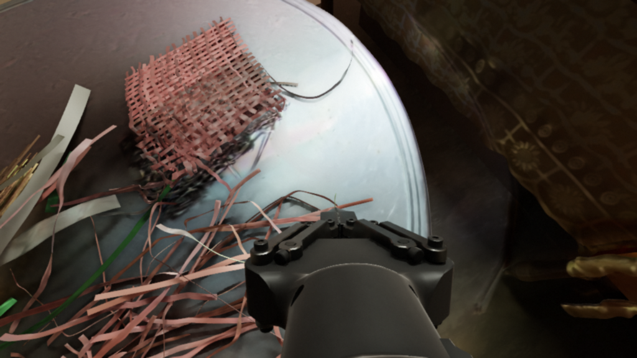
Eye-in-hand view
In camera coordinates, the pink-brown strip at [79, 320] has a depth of 29.7 cm.
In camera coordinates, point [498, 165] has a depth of 118.2 cm.
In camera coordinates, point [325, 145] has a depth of 40.8 cm.
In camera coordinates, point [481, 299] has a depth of 103.6 cm.
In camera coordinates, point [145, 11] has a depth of 54.1 cm.
